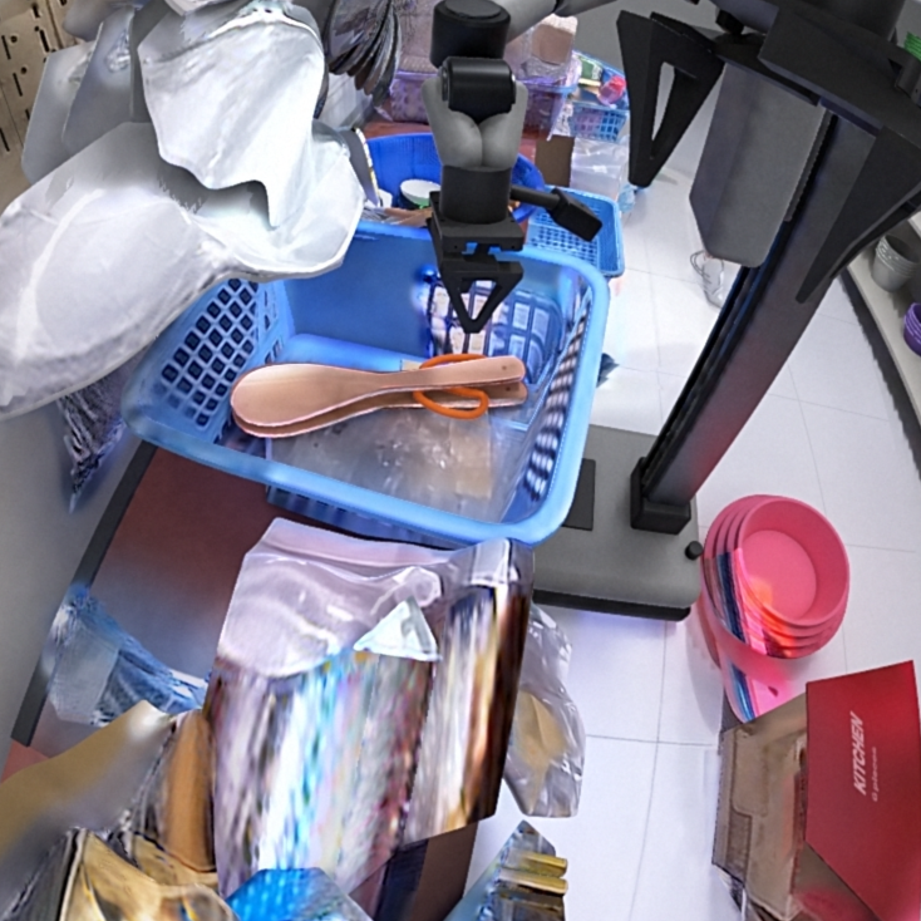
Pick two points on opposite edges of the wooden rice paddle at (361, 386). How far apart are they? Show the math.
Actual size ≈ 31.9 cm
Endpoints: (231, 397), (525, 374)
Size in the image = √((525 − 231)² + (397 − 374)²) = 295 px
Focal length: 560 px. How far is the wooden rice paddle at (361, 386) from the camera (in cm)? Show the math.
Distance from the camera = focal length × actual size / size in the image = 560 × 31.9 / 295 = 60.6 cm
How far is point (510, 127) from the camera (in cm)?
38.6
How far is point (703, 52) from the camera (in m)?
0.186
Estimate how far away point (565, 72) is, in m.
0.950
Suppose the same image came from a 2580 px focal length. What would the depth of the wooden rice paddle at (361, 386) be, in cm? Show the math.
Distance from the camera = focal length × actual size / size in the image = 2580 × 31.9 / 295 = 279.0 cm
